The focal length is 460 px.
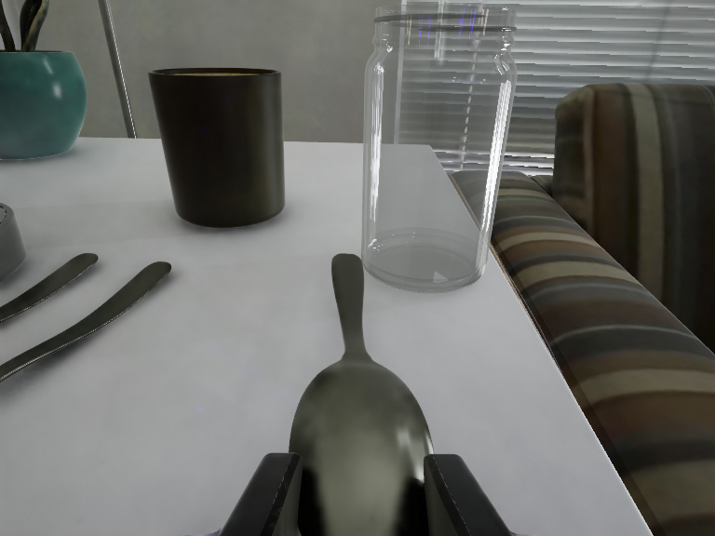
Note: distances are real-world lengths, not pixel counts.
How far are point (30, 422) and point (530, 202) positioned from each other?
1.641ft

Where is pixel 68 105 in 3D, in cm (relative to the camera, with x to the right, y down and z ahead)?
(-31.3, -17.6, 49.5)

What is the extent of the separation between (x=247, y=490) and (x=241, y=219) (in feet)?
0.891

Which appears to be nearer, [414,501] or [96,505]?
[414,501]

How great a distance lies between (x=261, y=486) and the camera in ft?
0.237

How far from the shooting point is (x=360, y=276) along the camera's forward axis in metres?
0.198

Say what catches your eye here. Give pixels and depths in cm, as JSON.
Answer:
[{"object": "clear glass jar", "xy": [408, 240], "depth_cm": 23.3}, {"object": "dark candle jar", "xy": [219, 169], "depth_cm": 30.5}, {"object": "silver fork", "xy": [105, 311], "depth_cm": 22.5}, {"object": "silver spoon", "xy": [366, 434], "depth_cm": 9.4}]

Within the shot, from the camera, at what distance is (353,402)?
10.1 cm

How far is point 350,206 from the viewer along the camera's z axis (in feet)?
1.248

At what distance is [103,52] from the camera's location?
927mm

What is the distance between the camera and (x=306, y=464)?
0.090 metres

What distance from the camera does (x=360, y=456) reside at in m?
0.090

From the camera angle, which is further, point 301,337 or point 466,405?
point 301,337

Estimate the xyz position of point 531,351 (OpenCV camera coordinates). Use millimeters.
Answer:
(78, 37, 206)

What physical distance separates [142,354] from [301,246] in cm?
13.1

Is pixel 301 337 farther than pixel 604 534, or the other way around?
pixel 301 337

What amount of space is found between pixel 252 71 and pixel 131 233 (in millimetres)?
152

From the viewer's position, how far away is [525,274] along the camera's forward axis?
39.1cm
